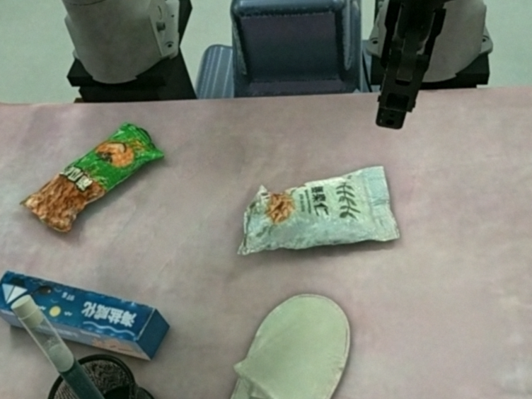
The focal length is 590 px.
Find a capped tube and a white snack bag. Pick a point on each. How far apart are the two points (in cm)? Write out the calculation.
Capped tube: pixel (48, 344), depth ≈ 57.1 cm
White snack bag: pixel (301, 223), depth ≈ 73.2 cm
Gap across the image ≈ 27.7 cm
Depth gap = 73.2 - 57.1 = 16.1 cm
Straight-line distance = sqrt(gap across the image^2 + depth gap^2) = sqrt(27.7^2 + 16.1^2) = 32.0 cm
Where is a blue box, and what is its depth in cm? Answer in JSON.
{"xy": [77, 315], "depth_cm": 68.3}
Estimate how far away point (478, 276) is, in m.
0.700
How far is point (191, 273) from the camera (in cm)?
76.0
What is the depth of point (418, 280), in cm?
70.8
